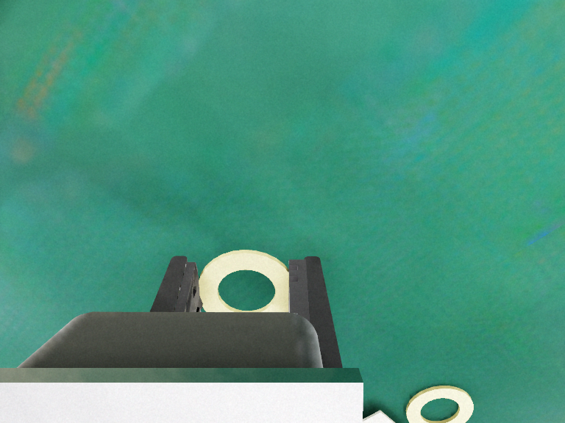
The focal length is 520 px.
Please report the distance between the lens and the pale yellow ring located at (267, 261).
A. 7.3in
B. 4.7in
B.
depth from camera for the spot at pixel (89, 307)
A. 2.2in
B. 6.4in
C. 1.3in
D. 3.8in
B.
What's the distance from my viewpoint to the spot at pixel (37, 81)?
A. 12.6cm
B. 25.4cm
A.
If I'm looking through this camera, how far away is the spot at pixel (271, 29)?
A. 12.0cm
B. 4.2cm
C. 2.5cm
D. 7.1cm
A.
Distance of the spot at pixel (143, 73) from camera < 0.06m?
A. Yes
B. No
B.
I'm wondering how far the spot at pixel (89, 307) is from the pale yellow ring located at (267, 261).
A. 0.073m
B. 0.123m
A.
